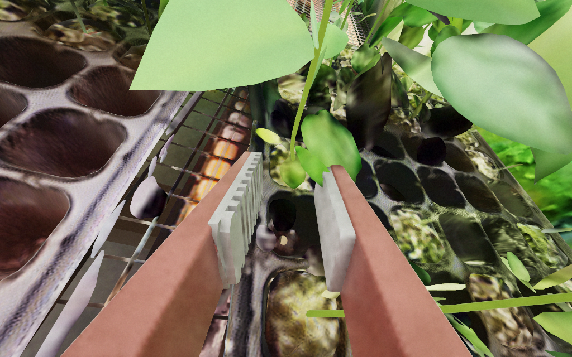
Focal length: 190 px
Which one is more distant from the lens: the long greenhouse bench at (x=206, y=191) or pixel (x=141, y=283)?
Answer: The long greenhouse bench at (x=206, y=191), it's more distant.
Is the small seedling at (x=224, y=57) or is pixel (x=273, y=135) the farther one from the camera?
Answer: Farther: pixel (x=273, y=135)
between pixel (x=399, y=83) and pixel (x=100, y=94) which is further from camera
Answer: Probably pixel (x=399, y=83).
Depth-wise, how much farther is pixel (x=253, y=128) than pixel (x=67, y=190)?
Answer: That's about 5.8 cm.
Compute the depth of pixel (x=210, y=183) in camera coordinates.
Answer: The camera is 15.0 cm from pixel (x=210, y=183).
